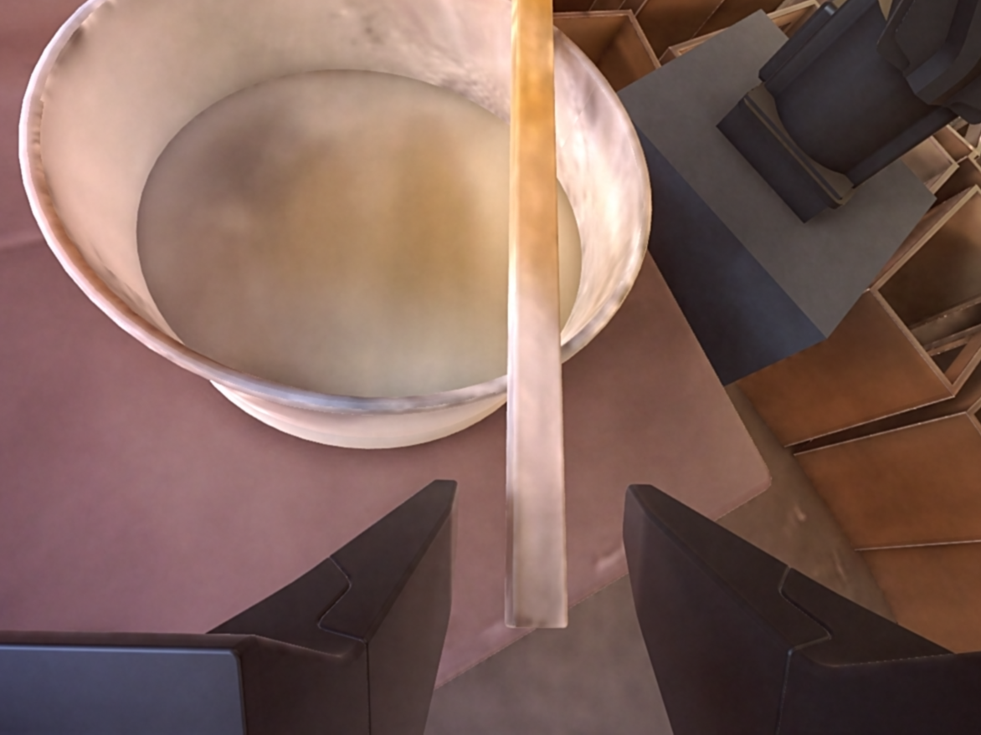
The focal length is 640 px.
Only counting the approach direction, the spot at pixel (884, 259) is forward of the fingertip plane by 8.0 inches.
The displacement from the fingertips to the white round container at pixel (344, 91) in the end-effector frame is 2.1 inches left, 3.1 inches up and 3.8 inches forward.
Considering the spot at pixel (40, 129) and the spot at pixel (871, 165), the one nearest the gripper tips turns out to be the spot at pixel (40, 129).
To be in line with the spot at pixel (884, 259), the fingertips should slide 6.9 inches right.
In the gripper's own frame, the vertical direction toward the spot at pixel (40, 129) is up.
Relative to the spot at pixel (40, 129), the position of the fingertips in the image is lower.
